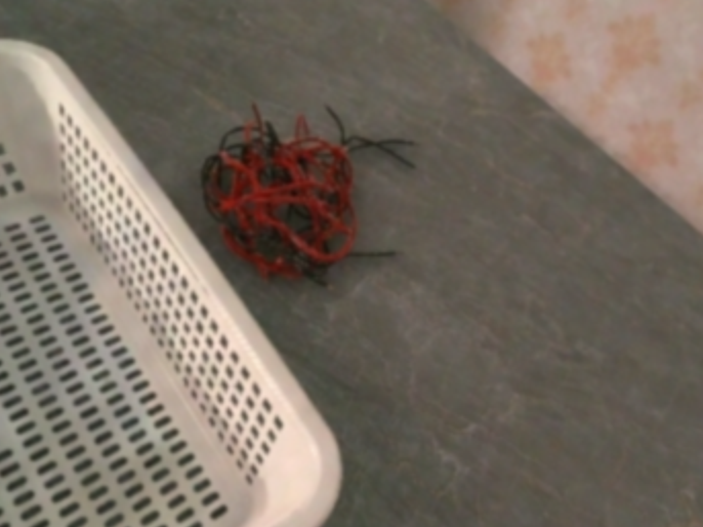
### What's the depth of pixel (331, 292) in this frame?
429 millimeters.

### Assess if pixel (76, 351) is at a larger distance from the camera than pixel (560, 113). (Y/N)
N.

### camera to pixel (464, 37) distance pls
659 millimeters.

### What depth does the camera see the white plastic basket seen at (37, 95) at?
387 millimeters.

